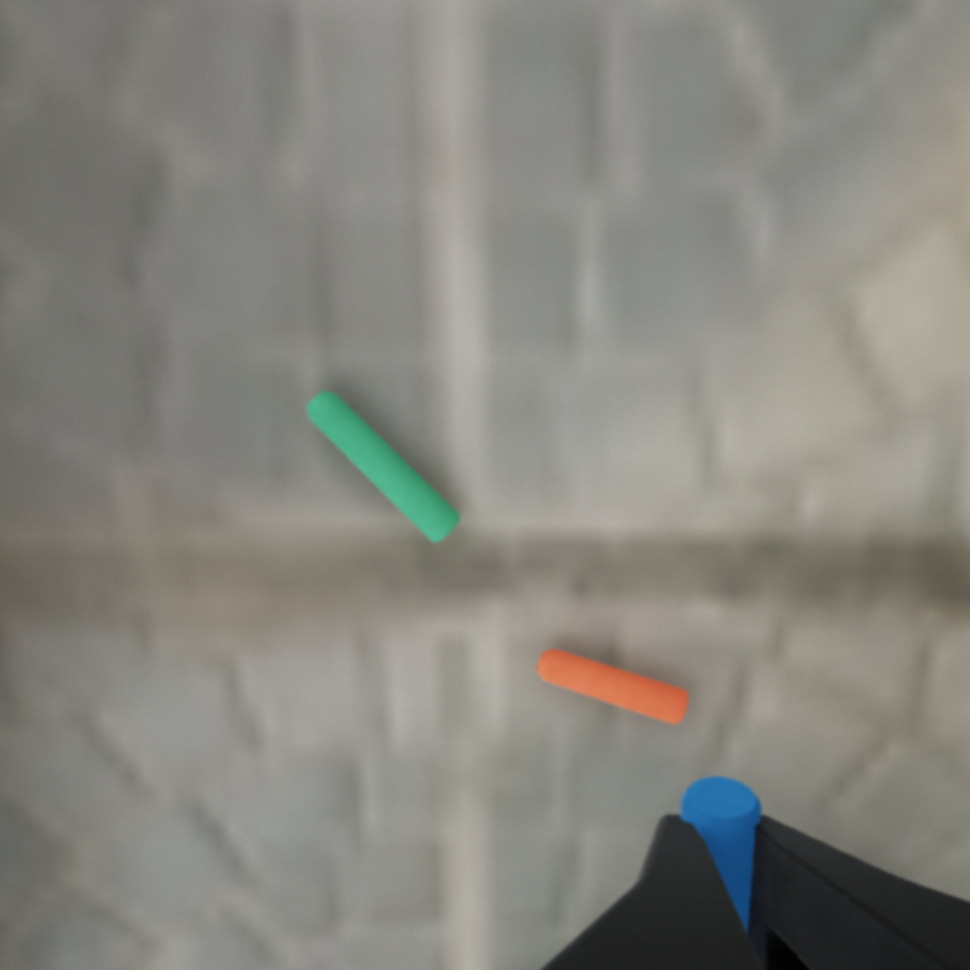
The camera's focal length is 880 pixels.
Input: Is the tool tip left of the green chalk at 383,458?
Options: Yes | No
Output: No
Input: Determine the axial distance between the fingertips and the green chalk at 383,458.
Options: 0.18 m | 0.10 m
Output: 0.10 m
Input: Before grasping, in my camera's picture, do I need to go up or down to point straight at the green chalk at 383,458?
Options: up | down
Output: up
